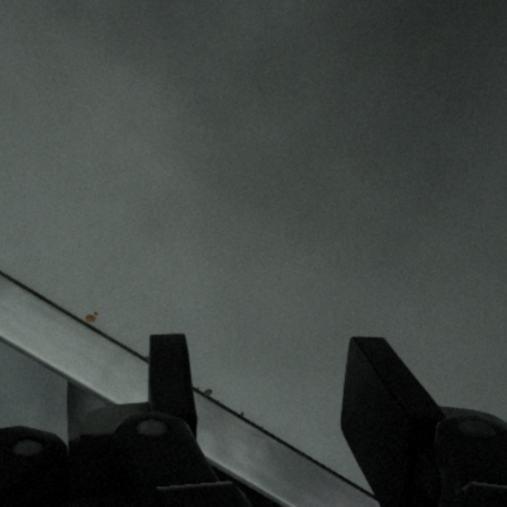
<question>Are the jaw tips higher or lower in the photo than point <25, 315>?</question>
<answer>lower</answer>
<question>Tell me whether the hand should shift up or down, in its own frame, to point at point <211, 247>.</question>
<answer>up</answer>
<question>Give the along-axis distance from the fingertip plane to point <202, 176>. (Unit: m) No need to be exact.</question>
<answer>approximately 0.06 m</answer>
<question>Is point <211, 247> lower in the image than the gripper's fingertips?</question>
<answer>no</answer>
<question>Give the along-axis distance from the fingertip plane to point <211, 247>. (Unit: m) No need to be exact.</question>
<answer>approximately 0.06 m</answer>
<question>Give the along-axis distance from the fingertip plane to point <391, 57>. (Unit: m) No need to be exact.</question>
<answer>approximately 0.06 m</answer>
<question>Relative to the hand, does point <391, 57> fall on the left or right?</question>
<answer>right</answer>
